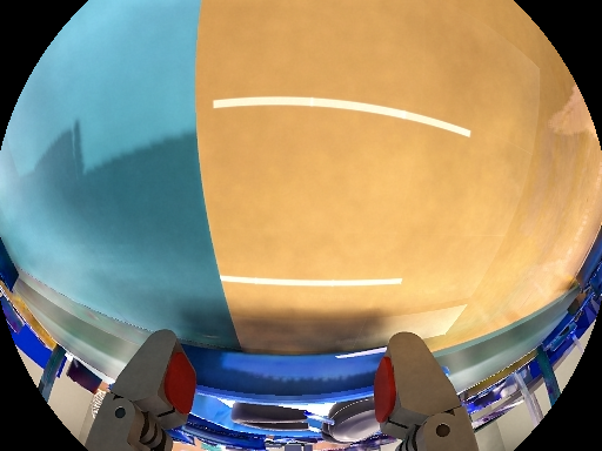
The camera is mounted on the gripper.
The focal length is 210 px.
[INFO] which nearer point (192,357) vs point (407,374): point (407,374)
[INFO] distance between point (372,358) and point (314,374) (mm): 41
[INFO] viewer distance to point (314,374) (mm): 115
[INFO] point-to-point distance point (233,354)–point (192,357) (mm): 32
